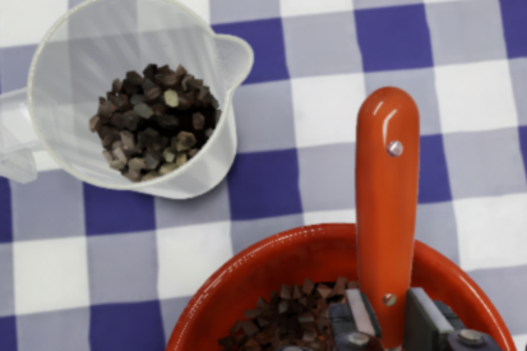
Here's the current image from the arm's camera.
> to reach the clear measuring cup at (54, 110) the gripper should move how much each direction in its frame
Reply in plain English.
My fingers reach the clear measuring cup at (54, 110) once I move 13.7 cm left, 7.2 cm up and 5.4 cm forward.
